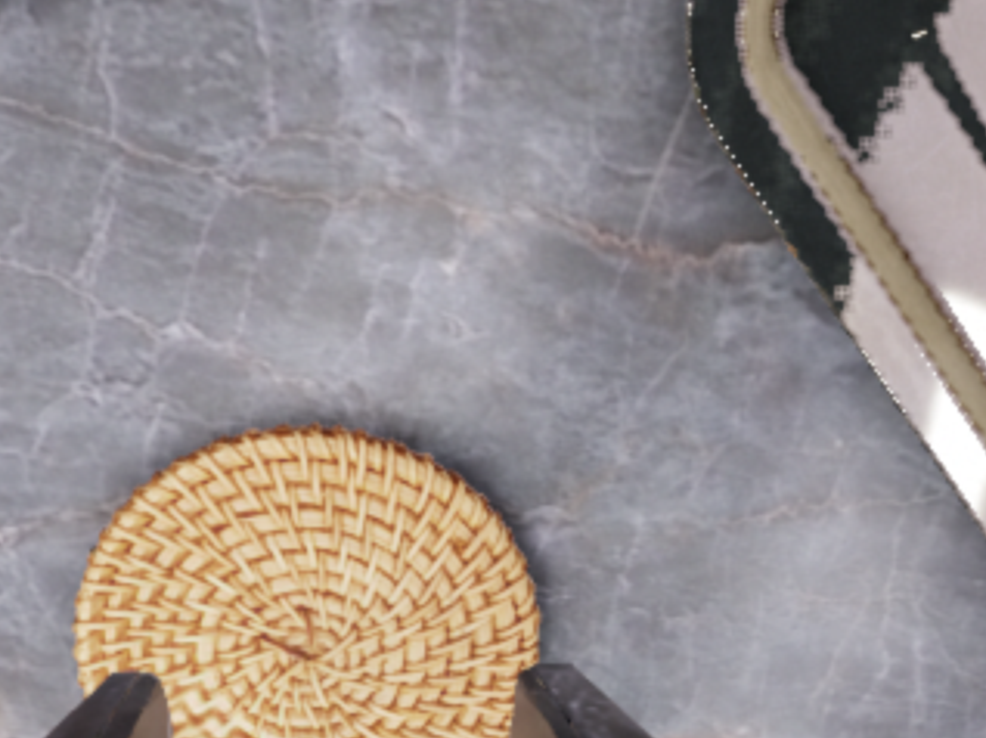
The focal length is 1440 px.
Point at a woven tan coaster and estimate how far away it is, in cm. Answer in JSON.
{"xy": [333, 618], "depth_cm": 30.5}
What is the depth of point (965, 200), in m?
0.286
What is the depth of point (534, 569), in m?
0.313
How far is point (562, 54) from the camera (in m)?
0.273
